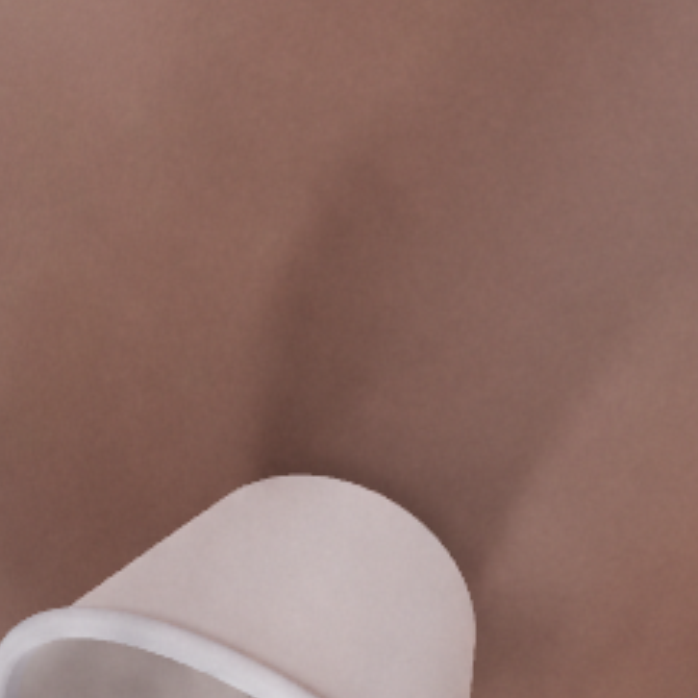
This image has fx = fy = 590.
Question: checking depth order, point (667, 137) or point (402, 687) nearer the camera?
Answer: The nearer one is point (402, 687).

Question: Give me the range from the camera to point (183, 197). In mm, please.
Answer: Roughly 194 mm from the viewpoint.

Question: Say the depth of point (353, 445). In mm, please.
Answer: Its depth is about 185 mm.

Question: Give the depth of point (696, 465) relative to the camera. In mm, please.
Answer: The depth is 156 mm.

